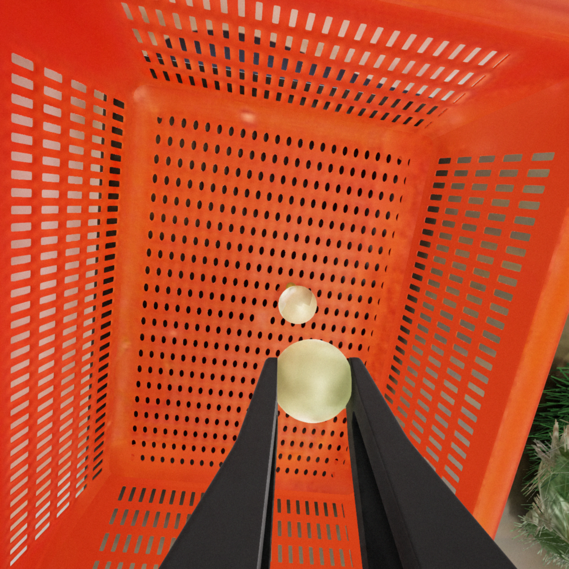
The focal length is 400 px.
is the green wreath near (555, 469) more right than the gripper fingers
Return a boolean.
True
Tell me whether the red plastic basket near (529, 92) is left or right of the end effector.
Right.
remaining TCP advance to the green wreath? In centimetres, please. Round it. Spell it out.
Four centimetres.
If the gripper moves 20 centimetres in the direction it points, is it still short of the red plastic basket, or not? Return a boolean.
False
